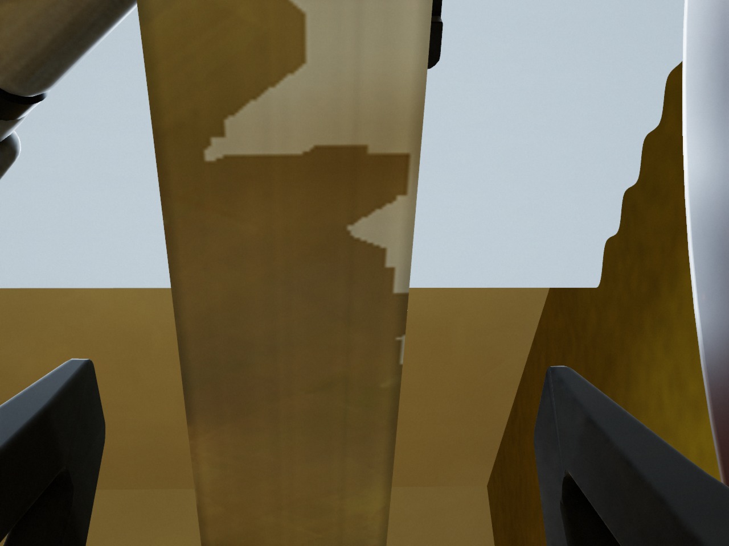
[INFO] sensor-to-point (393, 17) distance: 82 millimeters
[INFO] lens-to-point (275, 204) distance: 93 millimeters
[INFO] depth of point (286, 79): 85 millimeters
[INFO] point (314, 107) depth (from camera): 87 millimeters
[INFO] point (54, 421) depth (from camera): 95 millimeters
